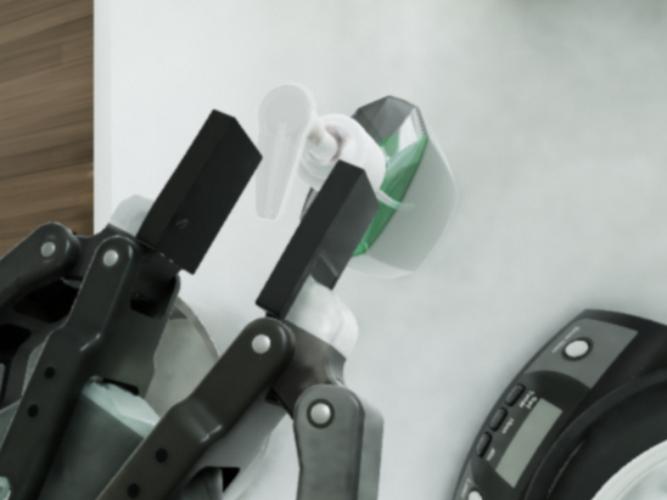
**At what distance from the camera does the surface at [74, 79] appear?
A) 164.3cm B) 276.7cm C) 466.2cm**
A

**What's the camera's distance to the surface at [649, 43]?
A) 53.5cm B) 33.5cm**
B

**Taking the surface at [234, 189] as the closer one, how much farther is the surface at [477, 33]?
A) 19.5cm B) 9.3cm**
A

**what is distance of the surface at [538, 155] to the camera
A) 34.3cm B) 10.9cm C) 23.4cm D) 16.0cm**
A

**What's the camera depth reading for the surface at [281, 440]?
A) 16.2cm B) 36.5cm C) 24.3cm D) 10.8cm**
B

**how far away is the surface at [366, 296] from the camera in this shot
A) 16.5cm B) 36.1cm C) 79.3cm D) 174.0cm**
B

